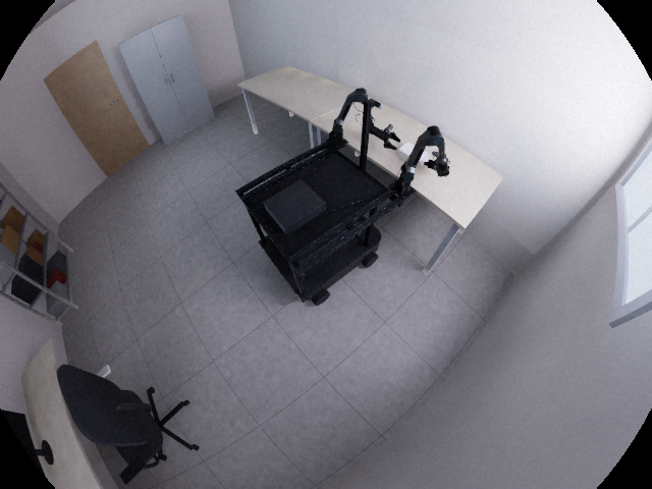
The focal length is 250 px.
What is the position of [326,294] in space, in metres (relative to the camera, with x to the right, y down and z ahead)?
(0.004, 0.363, 1.785)

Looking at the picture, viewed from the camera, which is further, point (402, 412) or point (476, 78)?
point (402, 412)

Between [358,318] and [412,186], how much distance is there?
1007 mm

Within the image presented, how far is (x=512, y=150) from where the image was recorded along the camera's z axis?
130.1 cm

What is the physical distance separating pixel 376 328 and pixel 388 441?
33.13 inches

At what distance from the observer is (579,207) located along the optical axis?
1.050 metres

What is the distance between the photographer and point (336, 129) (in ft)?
5.008

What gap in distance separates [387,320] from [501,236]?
4.047 feet

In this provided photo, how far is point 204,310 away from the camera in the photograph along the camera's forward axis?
1855 millimetres

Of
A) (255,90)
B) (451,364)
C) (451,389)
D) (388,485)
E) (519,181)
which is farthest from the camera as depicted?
(255,90)

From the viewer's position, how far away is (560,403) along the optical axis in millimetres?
395

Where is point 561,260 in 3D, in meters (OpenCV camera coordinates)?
(1.473, 0.099, 1.076)

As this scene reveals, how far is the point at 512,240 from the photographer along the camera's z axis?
171.7 cm

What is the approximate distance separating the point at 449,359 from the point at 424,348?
226mm

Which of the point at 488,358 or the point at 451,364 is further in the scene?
the point at 451,364

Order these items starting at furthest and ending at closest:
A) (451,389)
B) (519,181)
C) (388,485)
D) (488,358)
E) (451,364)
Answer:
1. (451,364)
2. (519,181)
3. (451,389)
4. (488,358)
5. (388,485)

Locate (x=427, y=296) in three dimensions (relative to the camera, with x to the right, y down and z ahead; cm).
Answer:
(80.2, 41.5, 185.0)

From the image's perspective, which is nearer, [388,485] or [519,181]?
[388,485]

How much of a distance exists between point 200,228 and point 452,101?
2477 millimetres

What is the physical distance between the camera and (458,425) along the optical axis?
82.7cm

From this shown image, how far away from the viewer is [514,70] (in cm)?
93.6

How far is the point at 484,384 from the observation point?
3.146 ft

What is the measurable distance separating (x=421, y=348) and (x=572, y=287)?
113.9 centimetres
